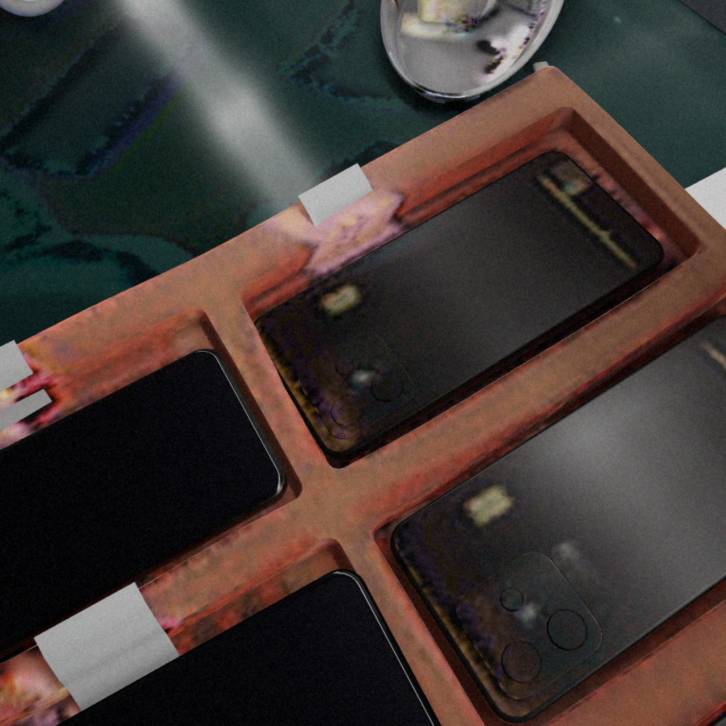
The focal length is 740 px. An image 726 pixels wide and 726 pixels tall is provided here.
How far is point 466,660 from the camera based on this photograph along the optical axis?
0.24 m

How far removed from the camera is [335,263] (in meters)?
0.33

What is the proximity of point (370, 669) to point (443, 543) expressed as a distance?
0.05 meters

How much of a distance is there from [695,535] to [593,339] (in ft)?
0.26

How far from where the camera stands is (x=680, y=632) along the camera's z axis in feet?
0.78

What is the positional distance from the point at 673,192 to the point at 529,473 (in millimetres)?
134

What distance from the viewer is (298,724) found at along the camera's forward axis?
0.774 feet

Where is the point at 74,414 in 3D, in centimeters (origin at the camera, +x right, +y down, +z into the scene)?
(-11.6, 2.1, 29.8)

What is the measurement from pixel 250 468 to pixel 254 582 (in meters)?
0.04

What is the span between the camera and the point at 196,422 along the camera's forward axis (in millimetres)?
291

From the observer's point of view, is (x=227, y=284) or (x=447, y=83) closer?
(x=227, y=284)

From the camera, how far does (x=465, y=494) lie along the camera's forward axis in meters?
0.26

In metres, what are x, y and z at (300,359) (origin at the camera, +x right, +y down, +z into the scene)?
(-0.025, -0.001, 0.298)

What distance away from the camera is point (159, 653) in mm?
256

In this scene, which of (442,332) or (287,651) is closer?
(287,651)

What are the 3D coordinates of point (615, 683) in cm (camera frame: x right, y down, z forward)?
(7.9, 10.1, 23.3)

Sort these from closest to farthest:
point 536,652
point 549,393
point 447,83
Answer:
point 536,652 < point 549,393 < point 447,83

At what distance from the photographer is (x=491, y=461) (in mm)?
280

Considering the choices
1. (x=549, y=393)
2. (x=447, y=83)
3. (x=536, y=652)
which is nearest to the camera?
(x=536, y=652)

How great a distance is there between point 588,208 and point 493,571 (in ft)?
0.52

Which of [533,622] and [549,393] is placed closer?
[533,622]

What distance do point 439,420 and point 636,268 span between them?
0.10 meters

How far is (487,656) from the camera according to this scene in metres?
0.24
